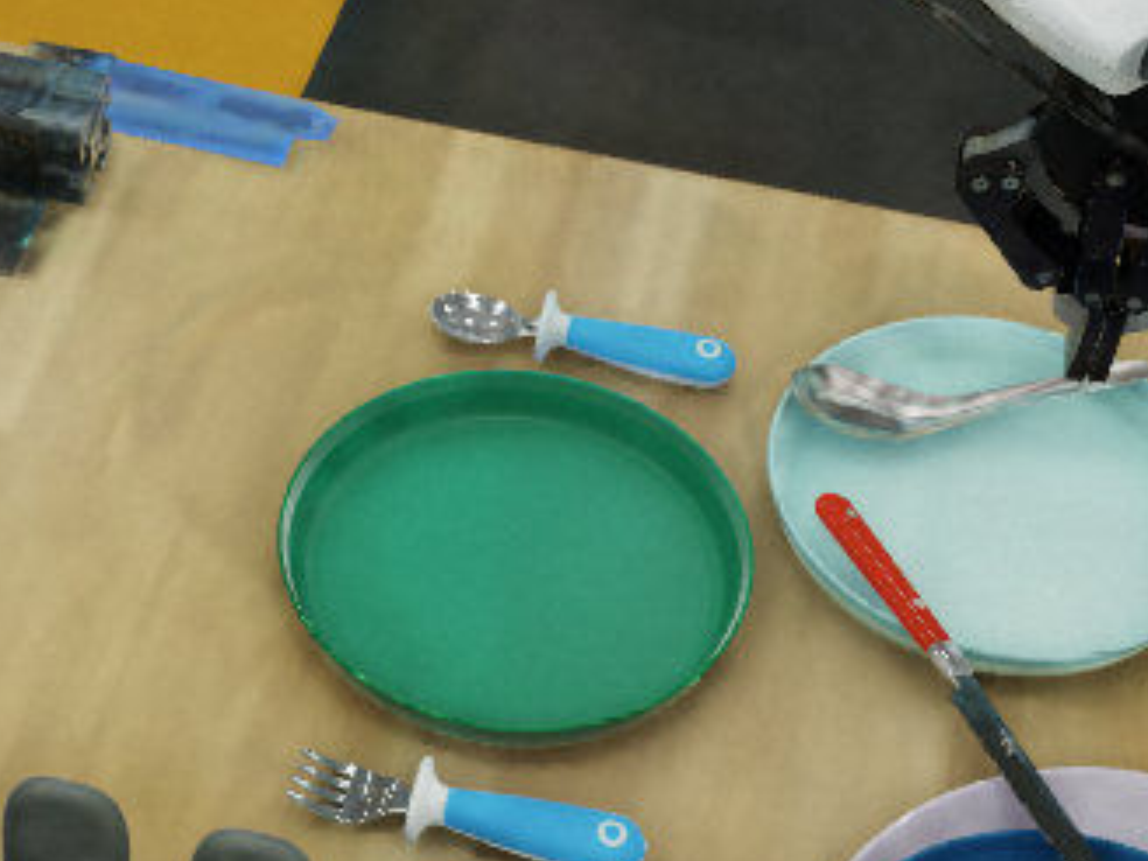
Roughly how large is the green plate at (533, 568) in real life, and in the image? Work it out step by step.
Real size ≈ 18.6 cm
Edges: (277, 556), (755, 556)
Size in the image = 755 − 277 = 478 px
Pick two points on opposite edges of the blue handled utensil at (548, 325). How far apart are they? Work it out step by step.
Real size ≈ 13.1 cm
Edges: (430, 305), (734, 358)
Size in the image = √((734 − 430)² + (358 − 305)²) = 309 px
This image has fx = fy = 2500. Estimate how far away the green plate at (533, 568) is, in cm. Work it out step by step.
Distance = focal length × real size ÷ size in the image = 2500 × 18.6 ÷ 478 = 97.3 cm
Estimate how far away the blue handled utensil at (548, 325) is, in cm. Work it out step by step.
Distance = focal length × real size ÷ size in the image = 2500 × 13.1 ÷ 309 = 106.0 cm
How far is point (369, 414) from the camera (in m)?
1.01
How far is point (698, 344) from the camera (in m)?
1.05
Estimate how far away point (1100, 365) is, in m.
0.90
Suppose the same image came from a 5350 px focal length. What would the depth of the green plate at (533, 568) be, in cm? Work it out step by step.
Distance = focal length × real size ÷ size in the image = 5350 × 18.6 ÷ 478 = 208.2 cm
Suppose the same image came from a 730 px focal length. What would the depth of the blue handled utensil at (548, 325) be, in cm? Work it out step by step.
Distance = focal length × real size ÷ size in the image = 730 × 13.1 ÷ 309 = 30.9 cm
